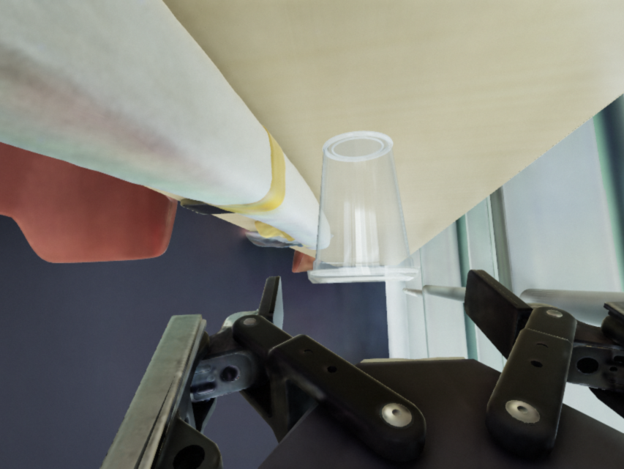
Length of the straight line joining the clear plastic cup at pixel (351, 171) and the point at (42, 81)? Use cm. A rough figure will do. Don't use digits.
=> twenty-two centimetres
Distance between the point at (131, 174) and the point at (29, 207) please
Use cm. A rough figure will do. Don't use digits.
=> one hundred twenty-one centimetres
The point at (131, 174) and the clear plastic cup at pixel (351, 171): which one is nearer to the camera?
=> the point at (131, 174)
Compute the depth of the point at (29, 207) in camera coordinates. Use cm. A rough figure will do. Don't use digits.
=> one hundred three centimetres
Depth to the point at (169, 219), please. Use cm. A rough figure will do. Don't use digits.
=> ninety-seven centimetres
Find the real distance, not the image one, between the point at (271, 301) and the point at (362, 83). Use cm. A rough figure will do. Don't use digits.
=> sixteen centimetres
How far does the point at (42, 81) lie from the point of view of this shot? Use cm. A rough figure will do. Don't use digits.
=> seven centimetres
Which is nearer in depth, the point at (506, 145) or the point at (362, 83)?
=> the point at (362, 83)
